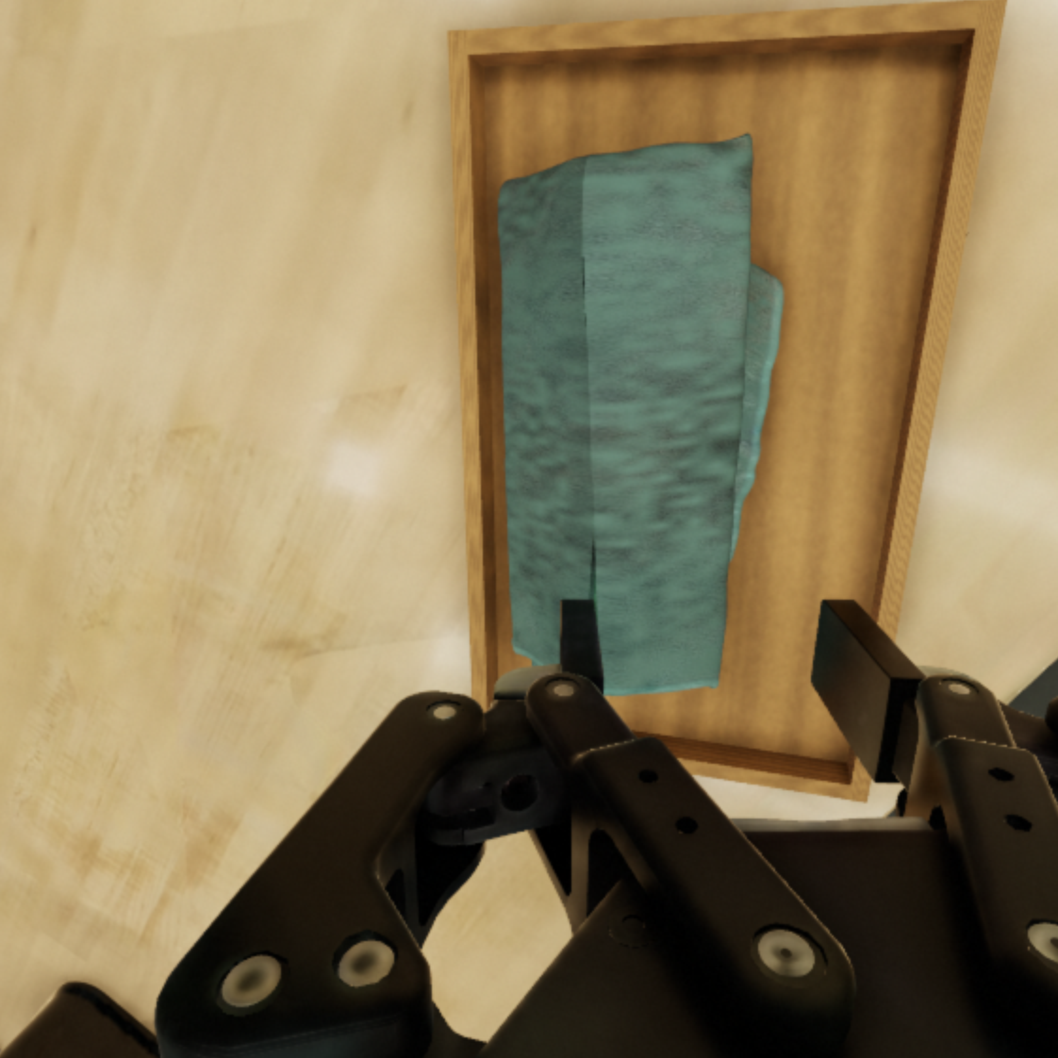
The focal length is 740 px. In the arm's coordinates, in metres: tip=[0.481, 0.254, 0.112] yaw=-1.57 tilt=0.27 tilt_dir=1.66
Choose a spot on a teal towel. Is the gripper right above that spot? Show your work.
Teal towel: at (615, 270)
Going straight down, the gripper lands at: (725, 491)
Error right in the picture ~ -0.042 m
Error up in the picture ~ 0.079 m
Picture right, in the arm's axes = (cos(yaw), sin(yaw)) = (cos(-1.57), sin(-1.57)) = (0.001, -1.000)
Picture up, in the arm's axes = (-sin(yaw), cos(yaw)) = (1.000, 0.001)
Move = error right * picture right + error up * picture up = -0.042 * (0.001, -1.000) + 0.079 * (1.000, 0.001) = (0.079, 0.042) m
Goal = tip + move = (0.481, 0.254) + (0.079, 0.042) = (0.560, 0.296) m
Distance to move = sqrt(0.079**2 + 0.042**2) = 0.089 m
Lined up (within 0.02 m)? 0.089 >= 0.02, so no
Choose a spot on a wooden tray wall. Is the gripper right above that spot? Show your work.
Wooden tray wall: at (596, 36)
Going straight down, the gripper lands at: (725, 491)
Error right in the picture ~ -0.060 m
Error up in the picture ~ 0.158 m
Picture right, in the arm's axes = (cos(yaw), sin(yaw)) = (cos(-1.57), sin(-1.57)) = (0.001, -1.000)
Picture up, in the arm's axes = (-sin(yaw), cos(yaw)) = (1.000, 0.001)
Move = error right * picture right + error up * picture up = -0.060 * (0.001, -1.000) + 0.158 * (1.000, 0.001) = (0.158, 0.060) m
Goal = tip + move = (0.481, 0.254) + (0.158, 0.060) = (0.639, 0.314) m
Distance to move = sqrt(0.158**2 + 0.060**2) = 0.169 m
Lined up (within 0.02 m)? 0.169 >= 0.02, so no
